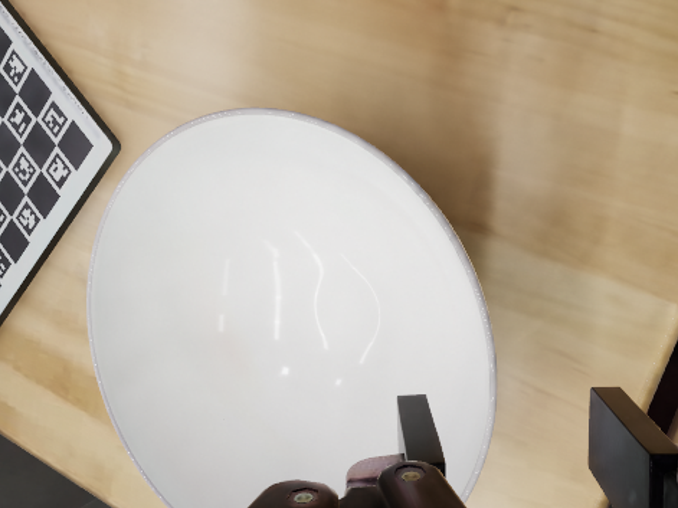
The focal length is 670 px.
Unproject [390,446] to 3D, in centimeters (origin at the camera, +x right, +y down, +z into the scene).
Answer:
(2.1, 7.9, 27.3)

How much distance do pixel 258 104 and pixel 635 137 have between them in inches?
6.61

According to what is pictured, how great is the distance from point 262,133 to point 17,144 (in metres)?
0.21

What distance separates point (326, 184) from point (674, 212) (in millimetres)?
132

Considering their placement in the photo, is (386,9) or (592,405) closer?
(592,405)

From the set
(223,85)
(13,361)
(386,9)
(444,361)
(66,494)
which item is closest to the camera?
(444,361)

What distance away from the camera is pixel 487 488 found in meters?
0.29

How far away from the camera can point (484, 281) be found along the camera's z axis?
0.28 metres

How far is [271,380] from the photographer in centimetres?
31.0

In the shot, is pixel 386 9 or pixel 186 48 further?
pixel 186 48

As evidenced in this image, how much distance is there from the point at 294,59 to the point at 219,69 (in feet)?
0.14

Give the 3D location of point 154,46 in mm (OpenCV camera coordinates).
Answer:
(-92, -104, 341)

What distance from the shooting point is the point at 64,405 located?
417 millimetres

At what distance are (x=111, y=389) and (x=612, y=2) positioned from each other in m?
0.25

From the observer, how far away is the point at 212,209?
285 mm

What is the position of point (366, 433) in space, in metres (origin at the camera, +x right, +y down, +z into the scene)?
(0.012, 0.077, 0.285)

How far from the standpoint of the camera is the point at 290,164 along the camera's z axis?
0.856ft

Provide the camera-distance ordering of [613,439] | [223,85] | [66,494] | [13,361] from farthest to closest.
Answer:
1. [66,494]
2. [13,361]
3. [223,85]
4. [613,439]

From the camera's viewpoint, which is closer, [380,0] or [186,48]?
[380,0]

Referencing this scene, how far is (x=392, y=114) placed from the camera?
286mm

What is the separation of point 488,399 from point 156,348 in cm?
15.9

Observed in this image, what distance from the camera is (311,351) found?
31.1 cm

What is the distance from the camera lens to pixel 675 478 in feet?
0.39
